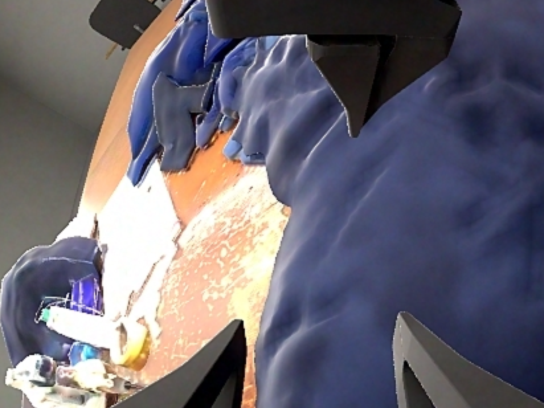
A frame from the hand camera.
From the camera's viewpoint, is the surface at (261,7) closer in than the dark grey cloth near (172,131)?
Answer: Yes
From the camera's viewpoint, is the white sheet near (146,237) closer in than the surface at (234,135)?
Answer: No
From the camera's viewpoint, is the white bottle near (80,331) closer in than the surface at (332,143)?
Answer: No
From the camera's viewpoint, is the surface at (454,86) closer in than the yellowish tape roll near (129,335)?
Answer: Yes
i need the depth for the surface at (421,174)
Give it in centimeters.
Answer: ~25.9 centimeters
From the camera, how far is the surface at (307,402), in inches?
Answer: ~10.1 inches
